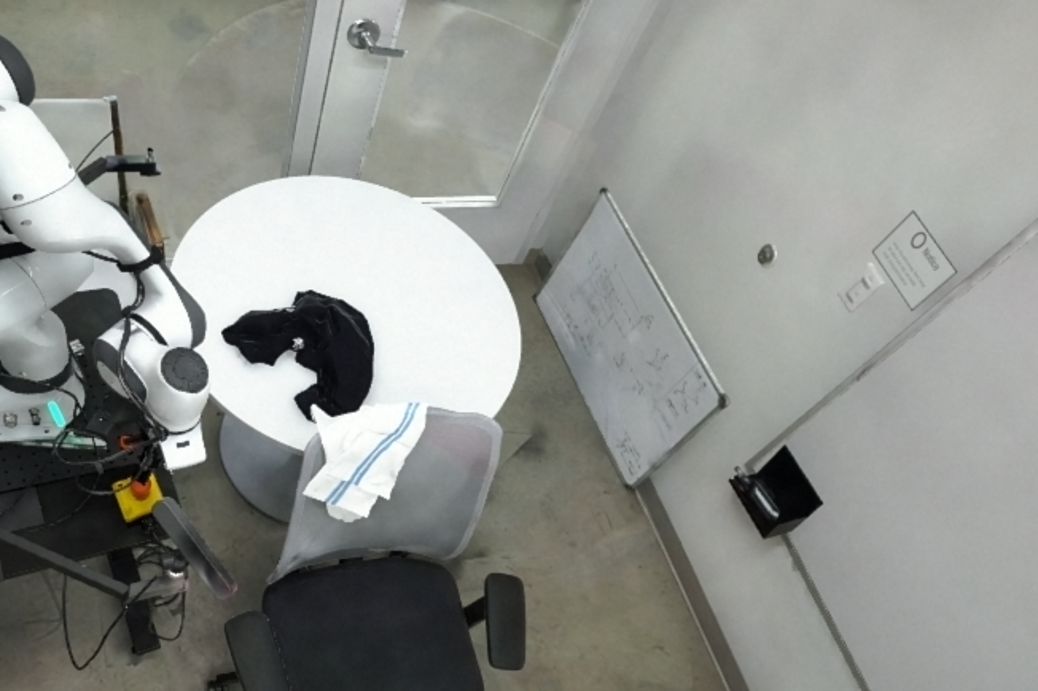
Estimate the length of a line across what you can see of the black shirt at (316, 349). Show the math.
Physical size ≈ 30.5 cm
Endpoints: (273, 309), (366, 396)
Apparent size = √((366 − 273)² + (396 − 309)²) = 127 px
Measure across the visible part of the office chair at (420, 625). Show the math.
Physical size ≈ 60.4 cm
Endpoints: (278, 560), (518, 670)
Apparent size = √((518 − 278)² + (670 − 560)²) = 264 px
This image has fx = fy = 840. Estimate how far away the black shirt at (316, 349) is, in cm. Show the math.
Depth = focal length × physical size / apparent size = 840 × 30.5 / 127 = 201.7 cm
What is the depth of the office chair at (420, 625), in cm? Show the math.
Depth = focal length × physical size / apparent size = 840 × 60.4 / 264 = 192.2 cm
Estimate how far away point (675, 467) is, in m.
2.803
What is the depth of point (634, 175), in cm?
278.7
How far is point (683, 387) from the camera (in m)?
2.678
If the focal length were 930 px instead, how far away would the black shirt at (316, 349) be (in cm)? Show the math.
Depth = focal length × physical size / apparent size = 930 × 30.5 / 127 = 223.3 cm
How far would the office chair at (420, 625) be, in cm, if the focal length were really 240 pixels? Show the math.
Depth = focal length × physical size / apparent size = 240 × 60.4 / 264 = 54.9 cm
